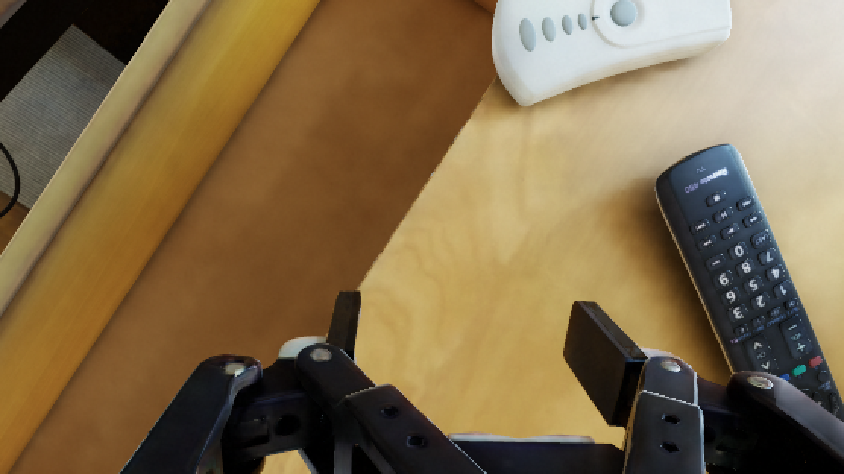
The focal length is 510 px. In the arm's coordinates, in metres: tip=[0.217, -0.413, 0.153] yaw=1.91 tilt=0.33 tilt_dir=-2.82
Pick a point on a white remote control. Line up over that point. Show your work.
White remote control: at (651, 17)
Going straight down, the gripper lands at: (423, 288)
Error right in the image ≈ 0.111 m
Error up in the image ≈ 0.151 m
Image right, in the arm's axes = (cos(yaw), sin(yaw)) = (cos(1.91), sin(1.91)) = (-0.333, 0.943)
Image up, in the arm's axes = (-sin(yaw), cos(yaw)) = (-0.943, -0.333)
Move = error right * image right + error up * image up = 0.111 * (-0.333, 0.943) + 0.151 * (-0.943, -0.333) = (-0.179, 0.054) m
New position = tip + move = (0.217, -0.413) + (-0.179, 0.054) = (0.038, -0.359) m
Length of the move = sqrt((-0.179)^2 + 0.054^2) = 0.187 m
Lined up to begin with (within 0.02 m)? 0.187 >= 0.02, so no
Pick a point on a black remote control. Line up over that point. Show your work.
Black remote control: at (753, 312)
Going straight down, the gripper lands at: (423, 288)
Error right in the image ≈ 0.184 m
Error up in the image ≈ -0.004 m
Image right, in the arm's axes = (cos(yaw), sin(yaw)) = (cos(1.91), sin(1.91)) = (-0.333, 0.943)
Image up, in the arm's axes = (-sin(yaw), cos(yaw)) = (-0.943, -0.333)
Move = error right * image right + error up * image up = 0.184 * (-0.333, 0.943) + (-0.004) * (-0.943, -0.333) = (-0.058, 0.175) m
New position = tip + move = (0.217, -0.413) + (-0.058, 0.175) = (0.159, -0.238) m
Length of the move = sqrt((-0.058)^2 + 0.175^2) = 0.184 m
Lined up to begin with (within 0.02 m)? 0.184 >= 0.02, so no
